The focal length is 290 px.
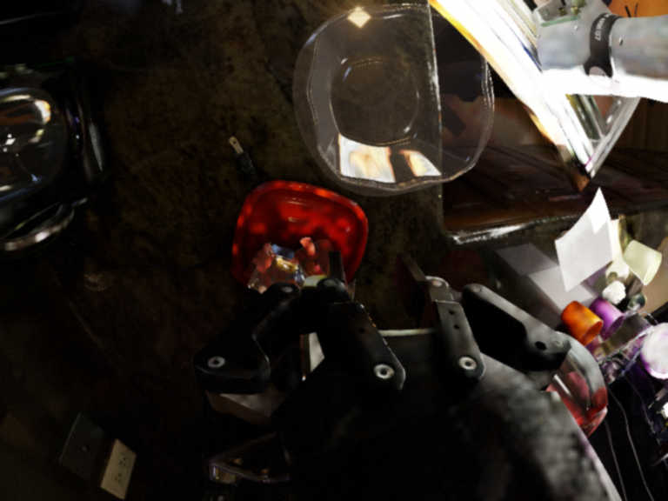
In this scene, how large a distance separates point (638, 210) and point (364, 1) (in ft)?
2.268

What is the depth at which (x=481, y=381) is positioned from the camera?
7.3cm

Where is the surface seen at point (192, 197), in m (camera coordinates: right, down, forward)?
(-0.169, -0.063, 0.315)

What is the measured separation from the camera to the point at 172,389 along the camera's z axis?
49.2 cm

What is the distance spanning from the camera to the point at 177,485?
497 mm

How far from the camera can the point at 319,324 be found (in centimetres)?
12.3

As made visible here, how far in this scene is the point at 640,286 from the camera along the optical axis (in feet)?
1.672

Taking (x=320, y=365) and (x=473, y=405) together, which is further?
(x=320, y=365)

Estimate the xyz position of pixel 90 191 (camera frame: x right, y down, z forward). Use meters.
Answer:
(-0.270, -0.065, 0.237)

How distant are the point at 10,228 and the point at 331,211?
17.18 inches

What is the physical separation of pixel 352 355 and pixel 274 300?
1.66 inches

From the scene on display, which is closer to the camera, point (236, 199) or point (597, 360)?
point (236, 199)

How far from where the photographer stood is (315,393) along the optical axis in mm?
70

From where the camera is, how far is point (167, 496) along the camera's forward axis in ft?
1.454

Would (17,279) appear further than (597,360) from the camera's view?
No

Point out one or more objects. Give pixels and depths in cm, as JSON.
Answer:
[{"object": "clear container", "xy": [395, 76], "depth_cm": 26.5}, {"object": "orange cup", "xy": [573, 319], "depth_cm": 44.5}, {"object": "white paper", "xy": [585, 244], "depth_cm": 40.1}]

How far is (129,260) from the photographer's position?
345 mm

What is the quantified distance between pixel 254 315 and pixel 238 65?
274 millimetres
